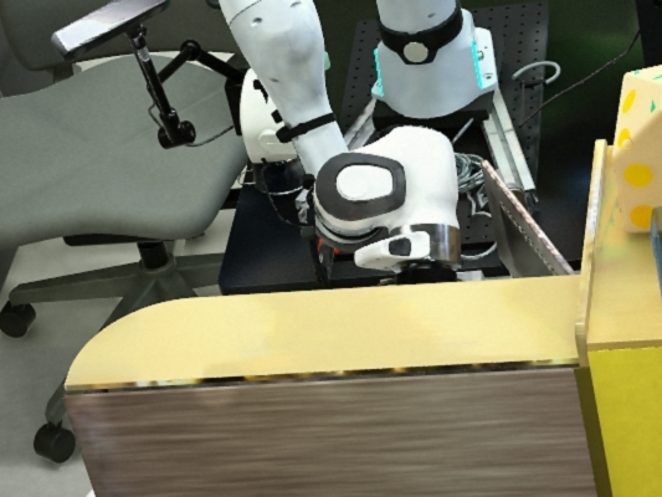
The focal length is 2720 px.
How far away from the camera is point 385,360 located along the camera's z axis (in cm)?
316.5

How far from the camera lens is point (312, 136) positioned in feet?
11.337

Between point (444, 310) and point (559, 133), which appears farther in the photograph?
point (559, 133)

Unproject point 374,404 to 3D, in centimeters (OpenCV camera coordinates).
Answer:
(5.1, 18.2, 318.0)

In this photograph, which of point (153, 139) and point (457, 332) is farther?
point (153, 139)

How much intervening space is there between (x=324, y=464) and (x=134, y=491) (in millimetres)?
247

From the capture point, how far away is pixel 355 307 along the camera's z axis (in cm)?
325.5

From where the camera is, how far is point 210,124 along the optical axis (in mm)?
4513

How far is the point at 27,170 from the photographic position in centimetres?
451.6

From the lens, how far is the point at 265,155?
3881 mm

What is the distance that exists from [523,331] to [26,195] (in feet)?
4.972

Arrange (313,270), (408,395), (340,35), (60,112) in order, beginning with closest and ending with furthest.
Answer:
1. (408,395)
2. (313,270)
3. (340,35)
4. (60,112)

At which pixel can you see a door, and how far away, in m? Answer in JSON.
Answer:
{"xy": [511, 209], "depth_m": 3.404}

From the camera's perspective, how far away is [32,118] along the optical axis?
15.209ft

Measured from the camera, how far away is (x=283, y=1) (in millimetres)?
3369

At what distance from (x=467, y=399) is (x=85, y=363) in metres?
0.470

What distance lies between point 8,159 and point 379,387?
153.4 centimetres

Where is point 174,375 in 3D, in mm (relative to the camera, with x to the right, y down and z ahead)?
(-185, 151, 3218)
